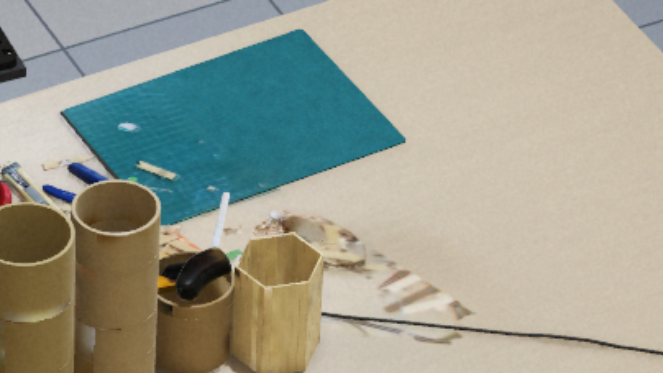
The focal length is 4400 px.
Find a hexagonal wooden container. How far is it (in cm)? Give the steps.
Location: (284, 278)
Opposite edges: (233, 302), (321, 305)
Apparent span = √((321 - 233)² + (305 - 302)²) = 88 px
True span ≈ 8.9 cm
Distance from the camera = focal length · true span / apparent span = 4400 · 8.9 / 88 = 445.0 cm
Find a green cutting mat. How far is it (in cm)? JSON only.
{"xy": [255, 120], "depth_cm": 464.9}
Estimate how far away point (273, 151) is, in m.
4.61
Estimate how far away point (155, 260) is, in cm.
423.8
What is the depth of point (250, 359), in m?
4.36
